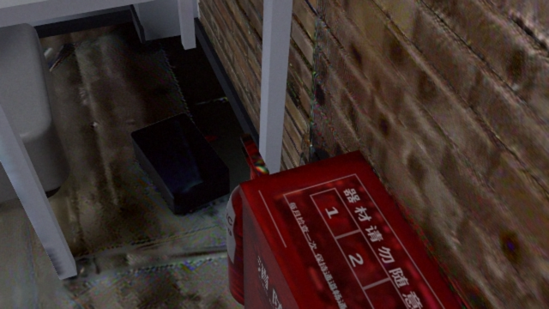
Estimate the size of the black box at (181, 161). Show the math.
True size ≈ 26.9 cm
Opposite edges: (154, 122), (209, 201)
Apparent size = sqrt((209 - 154)^2 + (201 - 122)^2) = 96 px
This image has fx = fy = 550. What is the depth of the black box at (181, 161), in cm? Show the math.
Distance = focal length * true size / apparent size = 550 * 26.9 / 96 = 154.1 cm
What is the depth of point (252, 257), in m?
0.908
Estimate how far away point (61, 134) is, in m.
1.410
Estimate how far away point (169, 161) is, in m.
1.417
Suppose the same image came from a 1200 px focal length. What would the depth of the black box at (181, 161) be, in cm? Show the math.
Distance = focal length * true size / apparent size = 1200 * 26.9 / 96 = 336.2 cm
